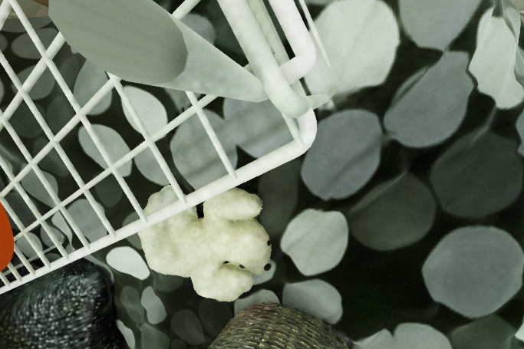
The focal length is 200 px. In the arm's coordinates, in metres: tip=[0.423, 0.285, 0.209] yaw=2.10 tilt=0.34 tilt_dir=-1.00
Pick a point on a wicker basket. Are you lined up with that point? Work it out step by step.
Wicker basket: pixel (318, 341)
Where the gripper would land: (302, 212)
Offset right in the image ≈ 0.026 m
Offset up in the image ≈ -0.150 m
Image right, in the arm's axes = (cos(yaw), sin(yaw)) = (cos(2.10), sin(2.10)) = (-0.505, 0.863)
Image up, in the arm's axes = (-sin(yaw), cos(yaw)) = (-0.863, -0.505)
Move = offset right · image right + offset up · image up = 0.026 · (-0.505, 0.863) + (-0.150) · (-0.863, -0.505) = (0.116, 0.098) m
Goal = tip + move = (0.423, 0.285) + (0.116, 0.098) = (0.539, 0.383) m
Distance to move = √(0.116² + 0.098²) = 0.152 m
Lined up (within 0.02 m)? 0.152 ≥ 0.02, so no
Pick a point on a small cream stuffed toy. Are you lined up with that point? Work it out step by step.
Small cream stuffed toy: pixel (234, 236)
Where the gripper would land: (302, 212)
Offset right in the image ≈ -0.070 m
Offset up in the image ≈ -0.031 m
Image right, in the arm's axes = (cos(yaw), sin(yaw)) = (cos(2.10), sin(2.10)) = (-0.505, 0.863)
Image up, in the arm's axes = (-sin(yaw), cos(yaw)) = (-0.863, -0.505)
Move = offset right · image right + offset up · image up = -0.070 · (-0.505, 0.863) + (-0.031) · (-0.863, -0.505) = (0.062, -0.045) m
Goal = tip + move = (0.423, 0.285) + (0.062, -0.045) = (0.485, 0.240) m
Distance to move = √(0.062² + (-0.045)²) = 0.077 m
Lined up (within 0.02 m)? 0.077 ≥ 0.02, so no
